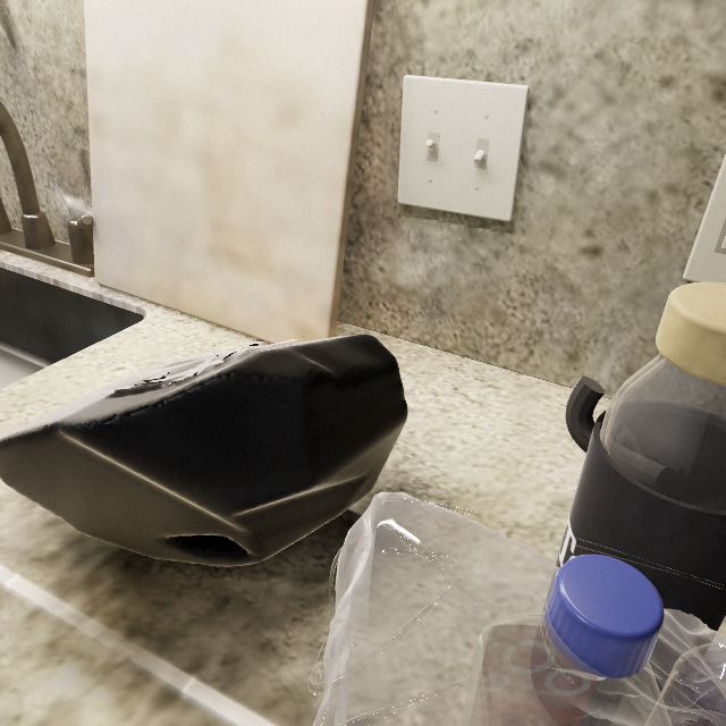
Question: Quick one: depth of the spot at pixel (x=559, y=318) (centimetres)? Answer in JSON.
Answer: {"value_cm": 55.6}

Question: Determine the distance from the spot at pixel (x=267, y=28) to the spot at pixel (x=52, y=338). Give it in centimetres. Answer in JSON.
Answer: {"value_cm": 53.0}

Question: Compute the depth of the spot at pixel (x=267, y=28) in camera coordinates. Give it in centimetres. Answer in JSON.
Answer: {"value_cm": 53.6}

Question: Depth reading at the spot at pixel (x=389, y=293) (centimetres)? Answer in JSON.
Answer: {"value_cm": 63.9}

